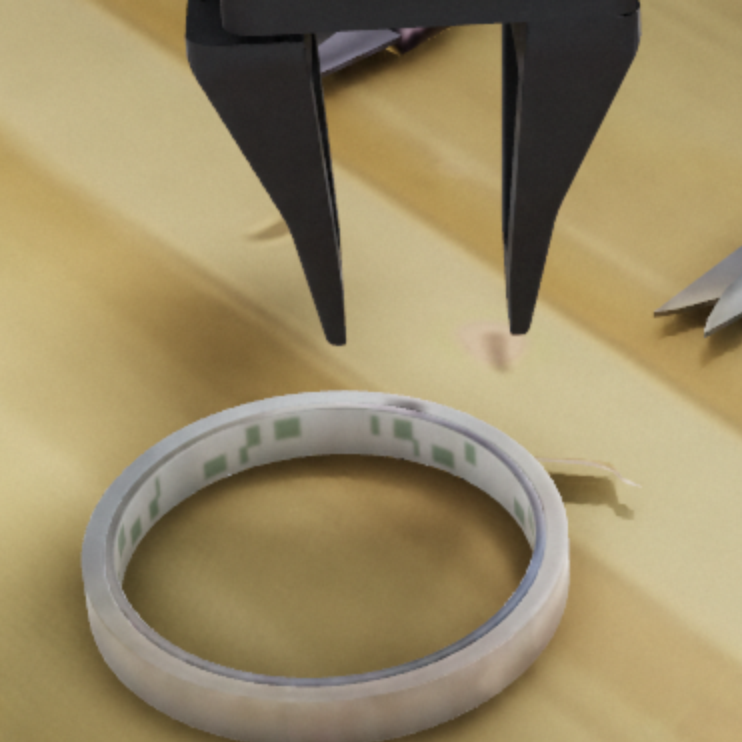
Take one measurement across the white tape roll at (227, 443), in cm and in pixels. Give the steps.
Physical span ≈ 9.3 cm
Opposite edges: (104, 492), (547, 645)
Span in the image = √((547 − 104)² + (645 − 492)²) = 469 px
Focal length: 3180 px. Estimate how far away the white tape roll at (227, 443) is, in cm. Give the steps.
Distance from the camera = focal length × physical span ÷ span in the image = 3180 × 9.3 ÷ 469 = 63.1 cm
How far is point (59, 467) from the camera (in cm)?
63.4
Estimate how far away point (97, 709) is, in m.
0.58
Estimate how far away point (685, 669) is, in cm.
58.6
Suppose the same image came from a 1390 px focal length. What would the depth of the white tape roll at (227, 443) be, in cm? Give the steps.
Distance from the camera = focal length × physical span ÷ span in the image = 1390 × 9.3 ÷ 469 = 27.6 cm
